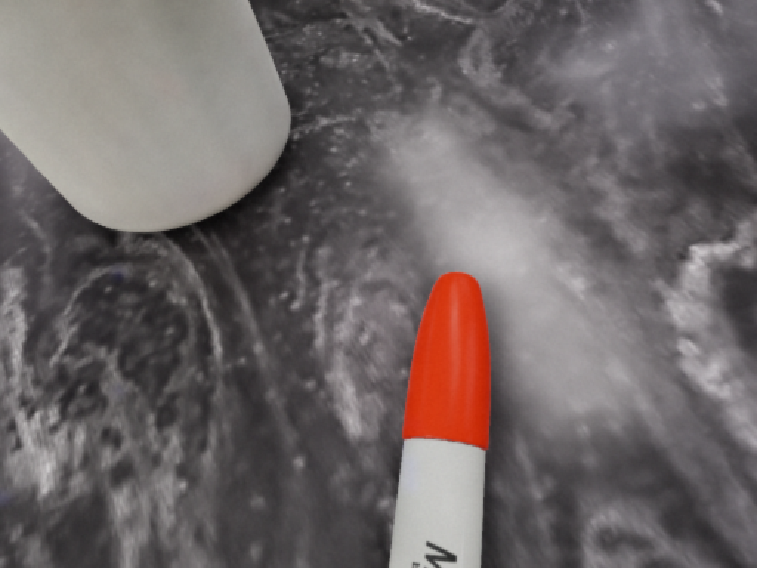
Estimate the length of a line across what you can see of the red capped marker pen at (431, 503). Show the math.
Physical span ≈ 2.1 cm
Edges: (396, 502), (483, 506)
Span in pixels = √((483 − 396)² + (506 − 502)²) = 87 px
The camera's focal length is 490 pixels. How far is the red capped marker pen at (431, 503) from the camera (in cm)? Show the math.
Distance = focal length × physical span / span in pixels = 490 × 2.1 / 87 = 11.8 cm
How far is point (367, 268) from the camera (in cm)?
16.9
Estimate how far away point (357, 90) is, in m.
0.220
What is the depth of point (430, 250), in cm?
16.9
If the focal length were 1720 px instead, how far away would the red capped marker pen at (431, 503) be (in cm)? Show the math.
Distance = focal length × physical span / span in pixels = 1720 × 2.1 / 87 = 41.5 cm
